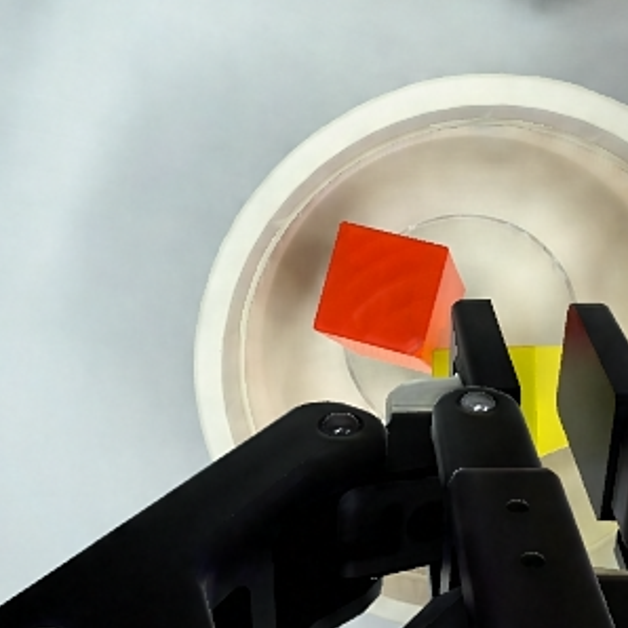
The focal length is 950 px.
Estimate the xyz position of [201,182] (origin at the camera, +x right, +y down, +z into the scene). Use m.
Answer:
(-0.035, -0.041, 0.305)

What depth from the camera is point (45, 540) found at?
13.05 inches

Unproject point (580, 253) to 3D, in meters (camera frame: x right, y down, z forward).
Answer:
(0.084, -0.018, 0.296)

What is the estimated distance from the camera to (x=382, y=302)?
0.239 metres

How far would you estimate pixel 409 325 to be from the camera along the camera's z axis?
236mm

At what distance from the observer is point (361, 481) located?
0.379 ft

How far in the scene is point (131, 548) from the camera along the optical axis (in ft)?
0.317

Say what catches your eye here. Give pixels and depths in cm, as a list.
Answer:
- red block (401, 293): 23.8 cm

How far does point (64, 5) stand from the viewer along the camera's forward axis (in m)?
0.296

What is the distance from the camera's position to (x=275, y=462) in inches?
4.39

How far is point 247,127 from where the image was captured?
11.86 inches

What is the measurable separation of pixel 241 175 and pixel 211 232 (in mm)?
20

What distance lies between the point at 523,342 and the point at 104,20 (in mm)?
162
